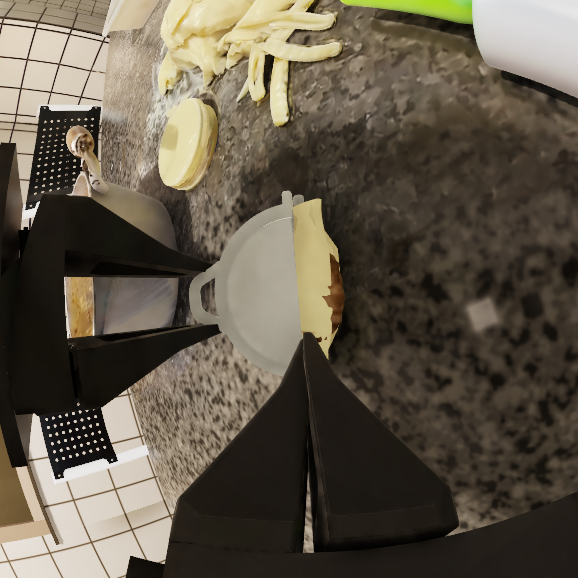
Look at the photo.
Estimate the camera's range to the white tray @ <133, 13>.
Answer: Roughly 0.354 m.
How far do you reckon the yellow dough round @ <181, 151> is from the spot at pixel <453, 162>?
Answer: My estimate is 0.198 m.
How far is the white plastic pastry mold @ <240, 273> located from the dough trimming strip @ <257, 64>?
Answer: About 0.142 m.
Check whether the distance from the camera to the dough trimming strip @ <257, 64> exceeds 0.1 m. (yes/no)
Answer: yes
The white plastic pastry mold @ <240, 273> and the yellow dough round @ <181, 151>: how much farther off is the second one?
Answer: My estimate is 0.092 m.
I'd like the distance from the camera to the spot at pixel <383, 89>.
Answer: Depth: 0.128 m.
